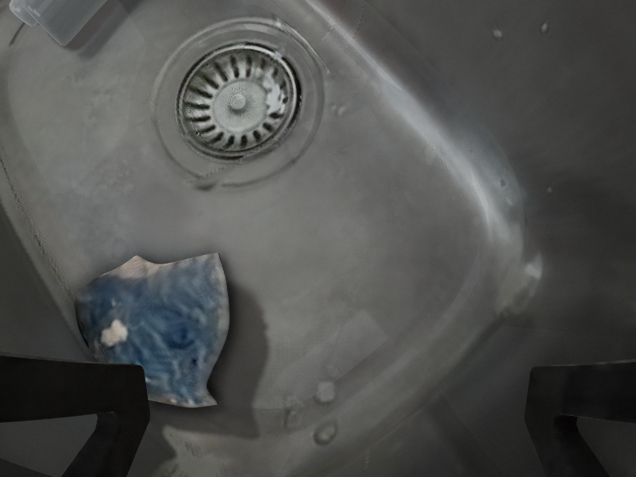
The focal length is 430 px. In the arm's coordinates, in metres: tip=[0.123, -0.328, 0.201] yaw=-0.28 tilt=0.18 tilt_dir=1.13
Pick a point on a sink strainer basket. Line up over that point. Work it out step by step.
Sink strainer basket: at (213, 109)
Spot straight below the gripper: (332, 325)
Error right in the picture ≈ -0.083 m
Error up in the picture ≈ 0.139 m
Picture right, in the arm's axes = (cos(yaw), sin(yaw)) = (cos(-0.28), sin(-0.28)) = (0.961, -0.276)
Picture up, in the arm's axes = (-sin(yaw), cos(yaw)) = (0.276, 0.961)
Move = error right × picture right + error up × picture up = -0.083 × (0.961, -0.276) + 0.139 × (0.276, 0.961) = (-0.041, 0.156) m
New position = tip + move = (0.123, -0.328) + (-0.041, 0.156) = (0.082, -0.172) m
Distance to move = √((-0.041)² + 0.156²) = 0.161 m
Lined up before moving (within 0.02 m)? 0.161 ≥ 0.02, so no
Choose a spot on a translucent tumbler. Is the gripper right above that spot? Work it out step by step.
Translucent tumbler: at (65, 9)
Spot straight below the gripper: (332, 325)
Error right in the picture ≈ -0.184 m
Error up in the picture ≈ 0.196 m
Picture right, in the arm's axes = (cos(yaw), sin(yaw)) = (cos(-0.28), sin(-0.28)) = (0.961, -0.276)
Picture up, in the arm's axes = (-sin(yaw), cos(yaw)) = (0.276, 0.961)
Move = error right × picture right + error up × picture up = -0.184 × (0.961, -0.276) + 0.196 × (0.276, 0.961) = (-0.123, 0.239) m
New position = tip + move = (0.123, -0.328) + (-0.123, 0.239) = (0.000, -0.089) m
Distance to move = √((-0.123)² + 0.239²) = 0.269 m
Lined up (within 0.02 m)? 0.269 ≥ 0.02, so no
